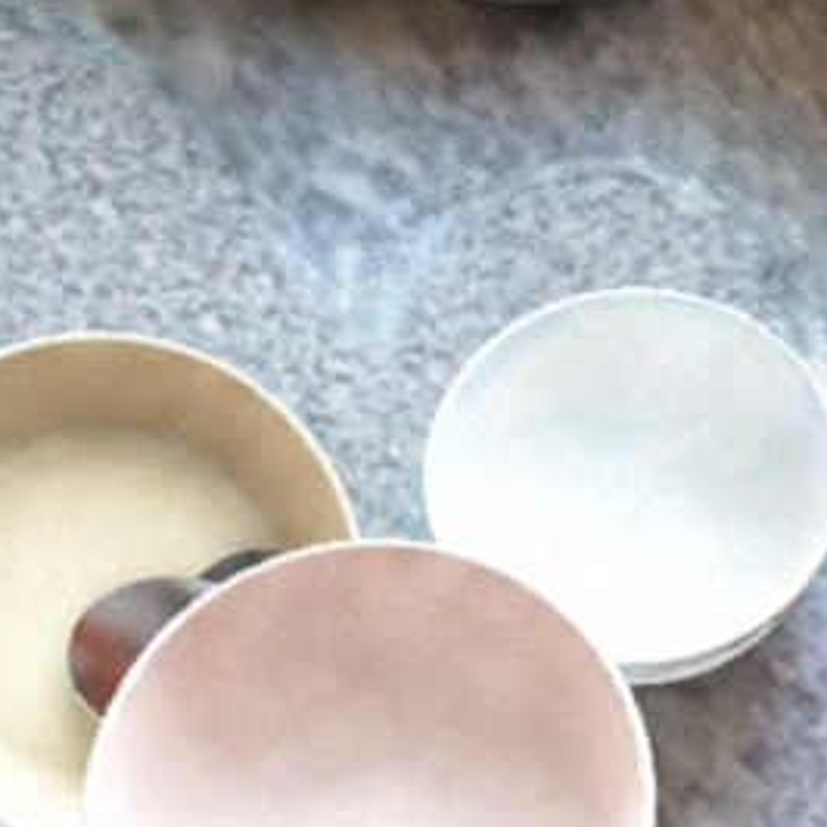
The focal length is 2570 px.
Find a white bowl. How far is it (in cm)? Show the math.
Pixel: (648, 498)
Edge pixels: (481, 348), (807, 587)
Span in the image = √((807 - 481)² + (587 - 348)²) = 404 px
Physical span ≈ 11.6 cm
Depth = focal length · physical span / span in the image = 2570 · 11.6 / 404 = 73.8 cm
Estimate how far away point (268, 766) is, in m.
0.570
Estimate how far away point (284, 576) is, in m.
0.544
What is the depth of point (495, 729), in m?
0.569
